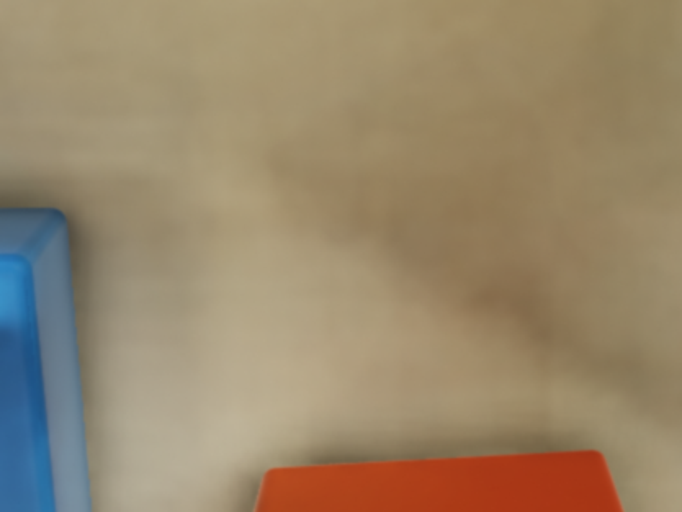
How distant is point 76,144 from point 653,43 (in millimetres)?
48

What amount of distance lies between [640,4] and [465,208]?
2.2cm

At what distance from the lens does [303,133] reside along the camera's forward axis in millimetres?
86

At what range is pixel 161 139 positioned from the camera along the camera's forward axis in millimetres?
85

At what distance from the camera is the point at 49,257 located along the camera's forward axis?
78 millimetres

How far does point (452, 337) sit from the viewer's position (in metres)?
0.092

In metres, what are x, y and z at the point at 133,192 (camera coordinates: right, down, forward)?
(-0.017, -0.005, 0.086)

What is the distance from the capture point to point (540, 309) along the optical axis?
3.60 inches

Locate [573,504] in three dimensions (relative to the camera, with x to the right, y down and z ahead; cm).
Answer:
(1.8, 1.9, 7.7)

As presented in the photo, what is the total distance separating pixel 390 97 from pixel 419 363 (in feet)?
0.078

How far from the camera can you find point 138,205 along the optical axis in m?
0.086

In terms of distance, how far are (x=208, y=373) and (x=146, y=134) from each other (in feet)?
0.069

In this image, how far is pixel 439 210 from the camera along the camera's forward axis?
0.088 meters

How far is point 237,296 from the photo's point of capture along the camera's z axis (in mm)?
89

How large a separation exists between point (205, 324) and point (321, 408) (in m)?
0.013

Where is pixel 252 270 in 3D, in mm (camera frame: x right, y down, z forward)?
(-7, 1, 89)

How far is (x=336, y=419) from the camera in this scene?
9.3cm

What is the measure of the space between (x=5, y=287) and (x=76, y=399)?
0.018 metres
